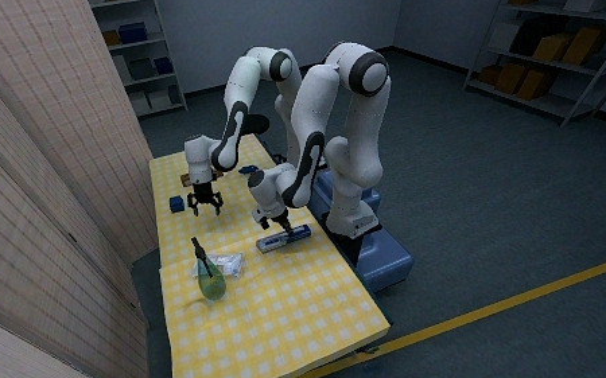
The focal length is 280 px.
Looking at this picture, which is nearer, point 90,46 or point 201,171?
point 201,171

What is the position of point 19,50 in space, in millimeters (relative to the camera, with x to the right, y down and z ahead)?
(-1193, -585, 1048)

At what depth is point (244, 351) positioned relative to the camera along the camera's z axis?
843mm

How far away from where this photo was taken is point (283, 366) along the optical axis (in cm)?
81.9

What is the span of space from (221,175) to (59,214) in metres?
0.775

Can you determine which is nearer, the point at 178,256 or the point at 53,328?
the point at 53,328

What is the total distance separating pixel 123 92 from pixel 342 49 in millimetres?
1272

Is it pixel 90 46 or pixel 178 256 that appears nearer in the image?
pixel 178 256

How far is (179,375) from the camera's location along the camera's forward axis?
77.6cm

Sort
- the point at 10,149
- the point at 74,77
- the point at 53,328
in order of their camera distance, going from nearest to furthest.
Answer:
the point at 53,328 → the point at 10,149 → the point at 74,77

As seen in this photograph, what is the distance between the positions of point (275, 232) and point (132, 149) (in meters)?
1.071

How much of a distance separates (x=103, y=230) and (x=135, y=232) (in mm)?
218

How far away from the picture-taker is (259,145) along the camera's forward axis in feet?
5.889

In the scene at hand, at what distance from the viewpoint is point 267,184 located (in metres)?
0.911

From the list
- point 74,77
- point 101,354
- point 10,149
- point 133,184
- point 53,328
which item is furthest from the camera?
point 133,184

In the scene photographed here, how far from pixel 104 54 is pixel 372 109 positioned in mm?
1355

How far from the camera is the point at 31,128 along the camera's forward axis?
1.150m

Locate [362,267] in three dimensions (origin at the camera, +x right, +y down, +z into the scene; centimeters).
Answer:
(32.7, 45.1, 162.6)

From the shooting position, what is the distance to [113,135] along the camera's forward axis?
4.822ft

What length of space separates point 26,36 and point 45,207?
0.749 m

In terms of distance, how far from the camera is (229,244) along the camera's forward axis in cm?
117.6

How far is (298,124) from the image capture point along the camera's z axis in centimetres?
83.3

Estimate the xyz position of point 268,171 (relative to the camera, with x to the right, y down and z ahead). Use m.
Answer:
(-0.121, -0.056, 0.927)
